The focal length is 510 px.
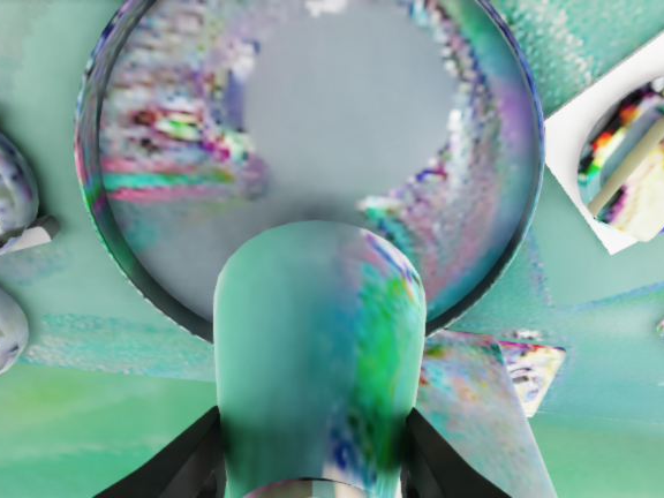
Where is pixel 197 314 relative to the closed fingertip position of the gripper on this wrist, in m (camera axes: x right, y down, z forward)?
(-0.045, -0.019, 0.063)

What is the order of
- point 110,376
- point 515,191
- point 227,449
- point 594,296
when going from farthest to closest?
1. point 110,376
2. point 594,296
3. point 515,191
4. point 227,449

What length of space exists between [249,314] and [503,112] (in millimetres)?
92

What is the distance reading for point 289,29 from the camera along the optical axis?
135 millimetres

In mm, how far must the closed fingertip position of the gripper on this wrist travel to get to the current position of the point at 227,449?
26

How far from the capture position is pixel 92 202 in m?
0.15

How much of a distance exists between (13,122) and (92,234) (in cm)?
4.4

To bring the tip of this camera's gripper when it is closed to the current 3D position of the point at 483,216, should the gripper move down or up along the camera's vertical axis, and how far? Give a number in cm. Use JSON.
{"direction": "up", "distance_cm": 5.3}

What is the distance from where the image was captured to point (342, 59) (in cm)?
13.9

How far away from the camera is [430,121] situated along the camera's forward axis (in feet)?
0.48

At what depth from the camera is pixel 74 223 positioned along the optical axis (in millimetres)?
183

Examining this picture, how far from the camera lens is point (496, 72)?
14.1cm

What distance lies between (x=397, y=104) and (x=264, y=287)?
66mm

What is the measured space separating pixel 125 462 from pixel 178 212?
16.5 centimetres

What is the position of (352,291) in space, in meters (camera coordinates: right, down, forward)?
(0.005, 0.010, 0.119)

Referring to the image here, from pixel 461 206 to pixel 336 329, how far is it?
0.240 ft

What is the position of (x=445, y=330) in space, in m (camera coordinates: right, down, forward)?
(0.047, 0.033, 0.209)

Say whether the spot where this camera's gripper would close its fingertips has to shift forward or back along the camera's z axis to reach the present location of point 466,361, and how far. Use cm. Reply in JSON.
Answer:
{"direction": "forward", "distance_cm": 7.3}

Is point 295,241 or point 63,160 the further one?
point 63,160

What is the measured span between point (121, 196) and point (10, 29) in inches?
2.19

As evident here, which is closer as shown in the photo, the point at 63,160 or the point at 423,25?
the point at 423,25

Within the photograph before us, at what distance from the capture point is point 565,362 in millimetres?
221

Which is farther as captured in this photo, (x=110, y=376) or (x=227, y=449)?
(x=110, y=376)

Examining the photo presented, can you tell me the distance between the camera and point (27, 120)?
0.16 meters

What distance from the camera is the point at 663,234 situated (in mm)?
186

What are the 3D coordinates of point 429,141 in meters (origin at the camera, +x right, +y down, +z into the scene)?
(0.029, -0.032, 0.151)

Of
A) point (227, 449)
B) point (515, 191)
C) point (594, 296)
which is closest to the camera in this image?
point (227, 449)
